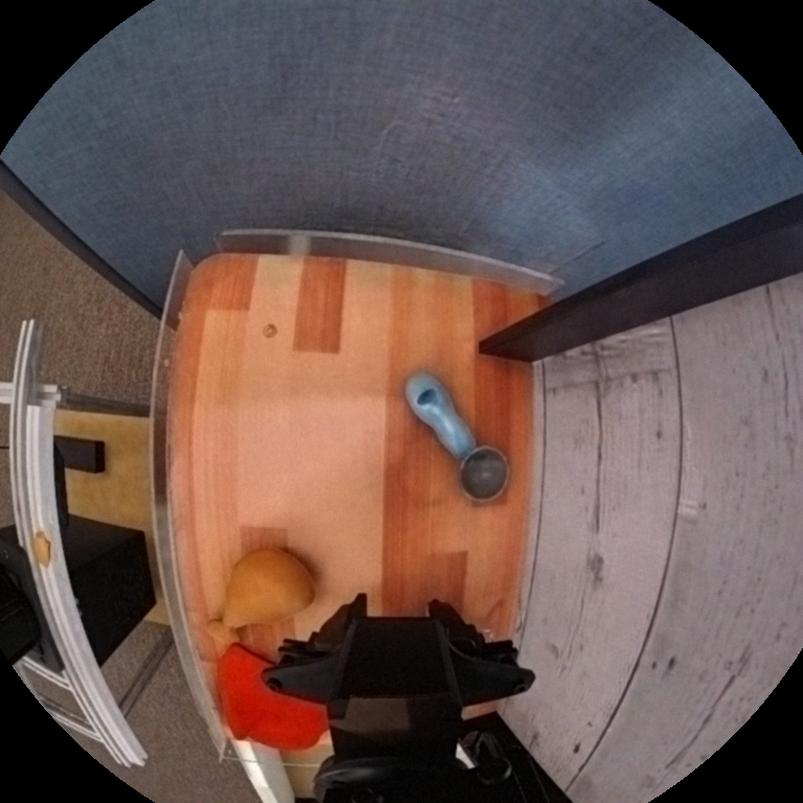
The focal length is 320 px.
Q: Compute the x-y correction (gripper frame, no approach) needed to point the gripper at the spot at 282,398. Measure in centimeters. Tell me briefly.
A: It's 6.8cm to the left and 11.7cm up.
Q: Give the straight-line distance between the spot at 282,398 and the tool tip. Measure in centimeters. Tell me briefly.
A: 13.8cm in a straight line.
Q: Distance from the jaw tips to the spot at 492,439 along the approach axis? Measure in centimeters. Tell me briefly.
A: The spot at 492,439: 6.0cm.
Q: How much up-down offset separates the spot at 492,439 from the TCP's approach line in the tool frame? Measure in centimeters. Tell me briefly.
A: Moving 9.4cm up aligns it.
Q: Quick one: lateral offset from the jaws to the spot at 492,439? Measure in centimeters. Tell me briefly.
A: Estimate: 6.5cm to the right.
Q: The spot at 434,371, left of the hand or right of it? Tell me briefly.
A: Going by the photo, right.
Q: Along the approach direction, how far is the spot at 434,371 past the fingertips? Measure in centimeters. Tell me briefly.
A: 4.8cm ahead.
